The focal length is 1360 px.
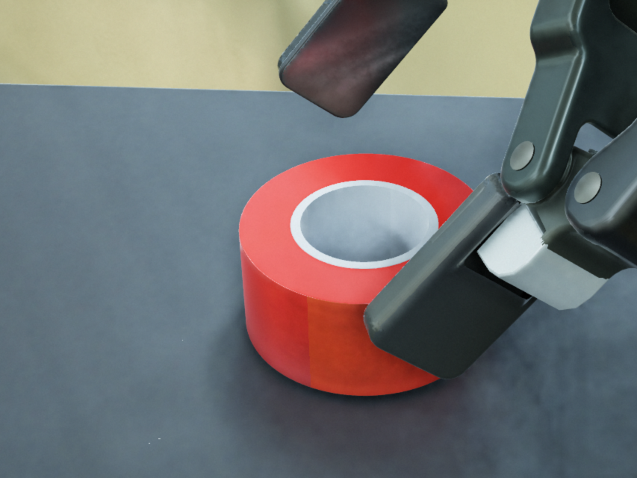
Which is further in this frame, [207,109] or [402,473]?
[207,109]

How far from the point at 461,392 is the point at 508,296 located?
0.146 feet

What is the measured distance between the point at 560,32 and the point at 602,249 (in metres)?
0.036

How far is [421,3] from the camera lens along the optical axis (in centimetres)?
30.3

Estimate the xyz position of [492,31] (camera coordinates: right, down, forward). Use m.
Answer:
(0.148, -0.177, 1.155)

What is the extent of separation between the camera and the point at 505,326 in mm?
239

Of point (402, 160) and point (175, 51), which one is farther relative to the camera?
point (175, 51)

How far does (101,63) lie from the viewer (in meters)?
1.255

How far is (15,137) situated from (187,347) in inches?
3.86

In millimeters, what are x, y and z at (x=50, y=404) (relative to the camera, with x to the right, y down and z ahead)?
(-54, 33, 274)

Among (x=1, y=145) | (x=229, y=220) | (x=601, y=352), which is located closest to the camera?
(x=601, y=352)

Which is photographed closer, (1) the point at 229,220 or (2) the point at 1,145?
(1) the point at 229,220

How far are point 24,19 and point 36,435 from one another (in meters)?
1.027

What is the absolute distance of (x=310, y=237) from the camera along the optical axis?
0.945 feet

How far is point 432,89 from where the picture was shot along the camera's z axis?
120.1 centimetres

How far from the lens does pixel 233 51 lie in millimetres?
1219

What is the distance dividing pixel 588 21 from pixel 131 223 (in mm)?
140

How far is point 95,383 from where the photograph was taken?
10.97 inches

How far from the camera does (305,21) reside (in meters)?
1.185

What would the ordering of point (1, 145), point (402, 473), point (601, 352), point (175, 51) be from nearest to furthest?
1. point (402, 473)
2. point (601, 352)
3. point (1, 145)
4. point (175, 51)

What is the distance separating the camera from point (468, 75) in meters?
1.186

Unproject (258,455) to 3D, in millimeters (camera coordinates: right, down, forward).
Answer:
(-12, 42, 261)
